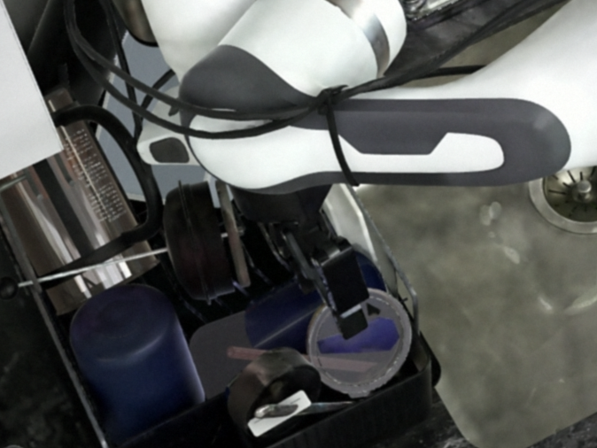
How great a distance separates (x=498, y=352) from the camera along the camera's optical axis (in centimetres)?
189.1

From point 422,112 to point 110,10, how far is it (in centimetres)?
34.5

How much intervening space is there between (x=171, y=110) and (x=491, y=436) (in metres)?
0.61

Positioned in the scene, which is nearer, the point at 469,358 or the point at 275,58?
the point at 275,58

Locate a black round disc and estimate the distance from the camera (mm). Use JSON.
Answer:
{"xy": [195, 222], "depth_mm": 1570}

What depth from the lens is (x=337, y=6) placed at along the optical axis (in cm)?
122.8

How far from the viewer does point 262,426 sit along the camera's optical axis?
4.979 ft

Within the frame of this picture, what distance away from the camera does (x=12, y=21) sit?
1.75 metres

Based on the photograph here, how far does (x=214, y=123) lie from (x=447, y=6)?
73.9 centimetres

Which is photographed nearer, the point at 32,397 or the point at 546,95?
the point at 546,95

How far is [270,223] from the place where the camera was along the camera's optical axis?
1.44m

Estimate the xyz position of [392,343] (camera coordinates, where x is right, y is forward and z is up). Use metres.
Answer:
(0.078, 1.580, -0.098)

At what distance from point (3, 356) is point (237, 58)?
0.67 metres

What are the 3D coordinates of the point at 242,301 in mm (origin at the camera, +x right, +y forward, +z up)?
(-52, 1767, -71)

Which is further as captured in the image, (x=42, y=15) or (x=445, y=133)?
(x=42, y=15)

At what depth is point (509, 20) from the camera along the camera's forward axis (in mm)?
1894

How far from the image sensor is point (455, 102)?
1126 mm

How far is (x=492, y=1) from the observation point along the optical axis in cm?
190.6
